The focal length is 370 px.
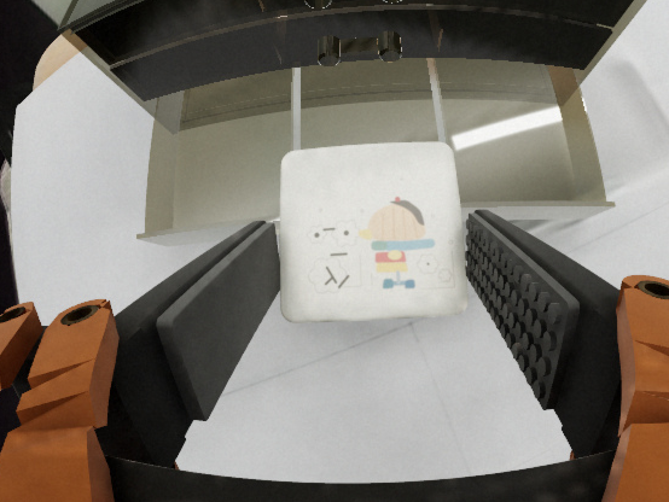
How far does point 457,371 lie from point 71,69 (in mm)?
361

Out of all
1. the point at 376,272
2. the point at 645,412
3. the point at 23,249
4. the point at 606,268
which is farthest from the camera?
the point at 23,249

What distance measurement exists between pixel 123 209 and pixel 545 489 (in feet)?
0.76

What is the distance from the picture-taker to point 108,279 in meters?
0.19

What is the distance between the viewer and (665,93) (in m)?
0.17

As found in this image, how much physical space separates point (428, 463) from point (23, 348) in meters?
0.17

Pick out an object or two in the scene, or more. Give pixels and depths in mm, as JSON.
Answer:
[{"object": "white square block", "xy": [359, 263], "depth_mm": 109}]

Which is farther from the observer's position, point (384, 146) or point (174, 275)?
point (384, 146)

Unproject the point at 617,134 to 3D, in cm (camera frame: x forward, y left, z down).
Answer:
(16.7, -16.6, -7.5)

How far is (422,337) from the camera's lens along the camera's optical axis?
164 millimetres

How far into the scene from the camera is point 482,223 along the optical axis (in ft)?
0.29

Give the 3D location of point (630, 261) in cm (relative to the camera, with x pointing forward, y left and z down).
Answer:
(15.5, -16.0, 0.2)

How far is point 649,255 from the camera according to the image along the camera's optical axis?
0.503ft

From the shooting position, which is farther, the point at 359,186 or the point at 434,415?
the point at 434,415

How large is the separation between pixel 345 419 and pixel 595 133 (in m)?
0.21

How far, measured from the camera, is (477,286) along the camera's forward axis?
0.09m

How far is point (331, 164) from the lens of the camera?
11.7cm

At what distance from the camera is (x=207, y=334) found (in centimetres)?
6.2
